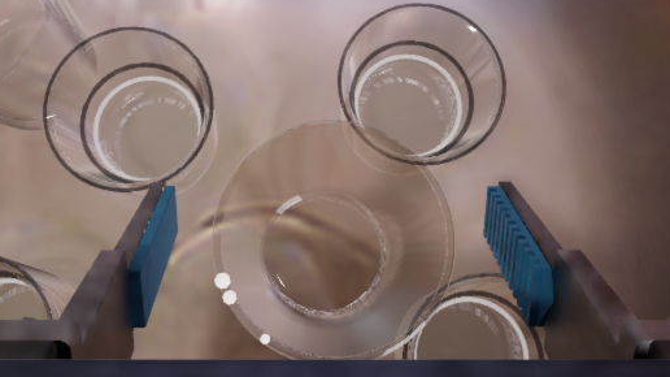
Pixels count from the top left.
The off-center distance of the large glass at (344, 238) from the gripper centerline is 0.008 metres to the right.
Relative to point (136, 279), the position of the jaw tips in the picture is higher.
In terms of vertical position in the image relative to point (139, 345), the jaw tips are further up.
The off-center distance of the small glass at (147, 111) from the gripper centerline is 0.072 metres to the left.
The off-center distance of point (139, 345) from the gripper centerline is 0.073 metres to the left.
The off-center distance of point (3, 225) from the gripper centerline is 0.130 metres to the left.
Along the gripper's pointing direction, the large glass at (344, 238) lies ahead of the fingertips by 0.060 metres.
